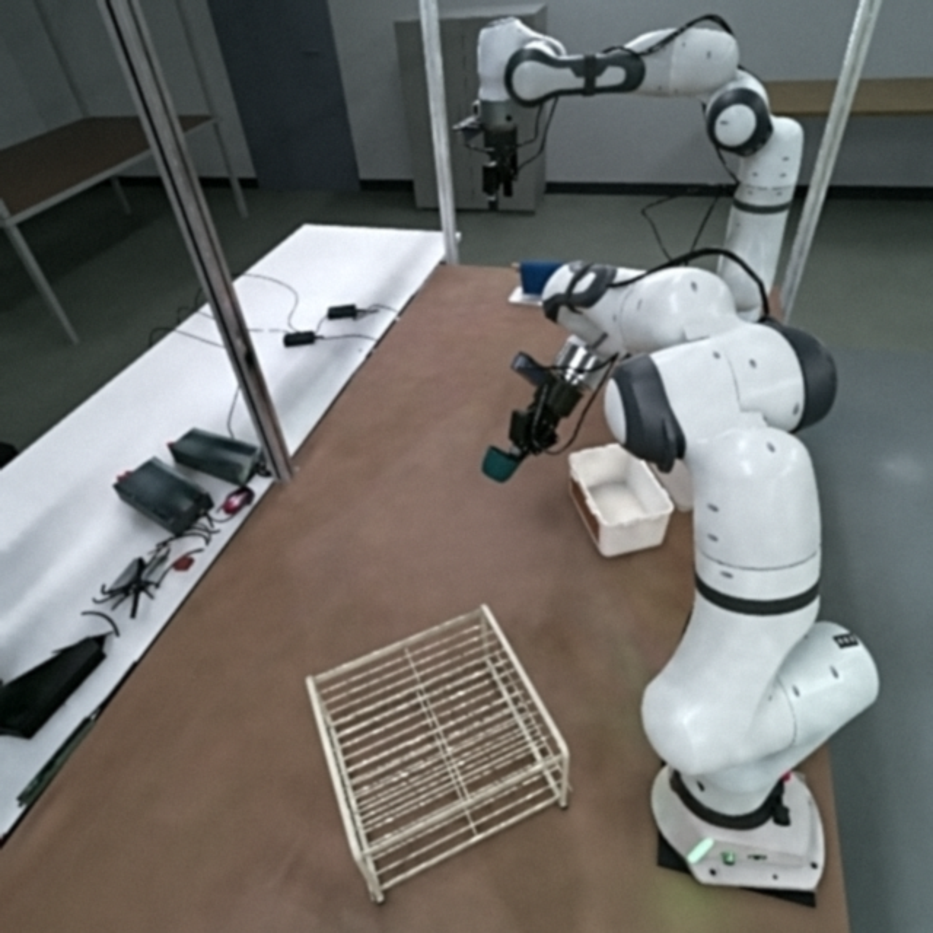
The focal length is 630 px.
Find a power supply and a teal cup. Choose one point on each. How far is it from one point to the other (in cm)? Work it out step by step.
Power supply: pixel (217, 451), depth: about 154.5 cm
Teal cup: pixel (493, 459), depth: about 107.2 cm
Offset in the image plane: about 65.4 cm
Depth offset = 154.5 - 107.2 = 47.3 cm
Distance = sqrt(offset in the image plane^2 + depth offset^2) = sqrt(65.4^2 + 47.3^2) = 80.7 cm
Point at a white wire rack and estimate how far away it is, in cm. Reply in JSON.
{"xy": [561, 792], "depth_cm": 90.4}
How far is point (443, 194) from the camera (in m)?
2.241
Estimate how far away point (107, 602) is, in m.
1.291
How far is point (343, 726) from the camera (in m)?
1.055
